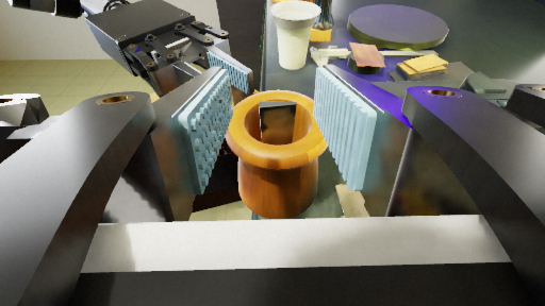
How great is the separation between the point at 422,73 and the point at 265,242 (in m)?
0.459

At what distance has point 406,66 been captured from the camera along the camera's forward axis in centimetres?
39.9

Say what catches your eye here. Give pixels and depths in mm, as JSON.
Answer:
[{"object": "caliper", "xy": [321, 53], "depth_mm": 450}, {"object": "round dark turntable", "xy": [370, 22], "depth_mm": 502}, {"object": "white cup", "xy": [299, 22], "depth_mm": 352}]

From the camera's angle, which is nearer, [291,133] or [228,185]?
[291,133]

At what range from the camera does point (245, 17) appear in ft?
3.431

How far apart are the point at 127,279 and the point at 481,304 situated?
0.024 meters

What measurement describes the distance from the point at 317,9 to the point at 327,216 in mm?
312

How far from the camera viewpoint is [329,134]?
8.4cm

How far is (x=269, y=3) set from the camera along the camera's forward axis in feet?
2.081

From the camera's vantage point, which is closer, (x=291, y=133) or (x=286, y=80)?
(x=291, y=133)

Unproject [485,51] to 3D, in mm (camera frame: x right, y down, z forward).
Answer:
(403, -192, 457)

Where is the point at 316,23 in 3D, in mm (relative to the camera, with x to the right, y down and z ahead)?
(86, -251, 470)

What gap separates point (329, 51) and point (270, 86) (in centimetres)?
14.8

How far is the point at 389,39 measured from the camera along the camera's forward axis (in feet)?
1.482

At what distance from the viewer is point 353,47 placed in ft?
1.399

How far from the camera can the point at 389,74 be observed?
40.9 centimetres

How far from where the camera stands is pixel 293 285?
17 millimetres

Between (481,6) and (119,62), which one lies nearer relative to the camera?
(119,62)
